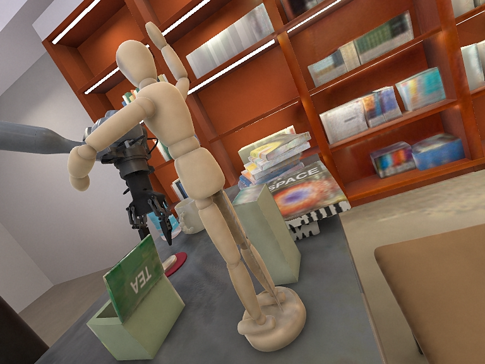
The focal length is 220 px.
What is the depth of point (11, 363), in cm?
53.0
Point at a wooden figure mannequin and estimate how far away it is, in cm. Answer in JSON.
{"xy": [264, 325], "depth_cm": 22.3}
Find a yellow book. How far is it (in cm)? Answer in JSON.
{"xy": [272, 148], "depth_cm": 66.5}
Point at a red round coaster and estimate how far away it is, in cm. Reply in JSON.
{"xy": [179, 256], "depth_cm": 52.7}
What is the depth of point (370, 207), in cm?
162.2
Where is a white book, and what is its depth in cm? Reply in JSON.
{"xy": [260, 162], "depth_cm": 65.8}
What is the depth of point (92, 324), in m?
0.287
